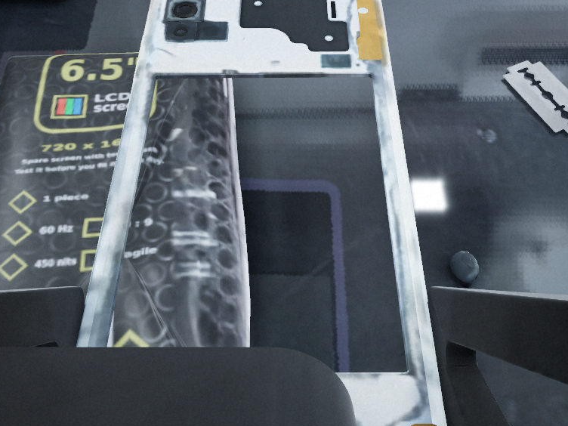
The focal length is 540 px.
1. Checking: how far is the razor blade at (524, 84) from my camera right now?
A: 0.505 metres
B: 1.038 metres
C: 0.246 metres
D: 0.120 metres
C
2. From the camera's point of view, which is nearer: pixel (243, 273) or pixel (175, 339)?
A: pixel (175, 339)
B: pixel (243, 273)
A
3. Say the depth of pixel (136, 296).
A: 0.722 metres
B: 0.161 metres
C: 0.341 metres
B
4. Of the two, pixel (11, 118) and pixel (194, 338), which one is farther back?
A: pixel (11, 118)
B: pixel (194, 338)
A
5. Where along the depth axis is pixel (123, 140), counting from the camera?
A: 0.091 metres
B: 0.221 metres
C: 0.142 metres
C
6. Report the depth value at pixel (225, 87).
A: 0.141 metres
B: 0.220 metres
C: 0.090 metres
B
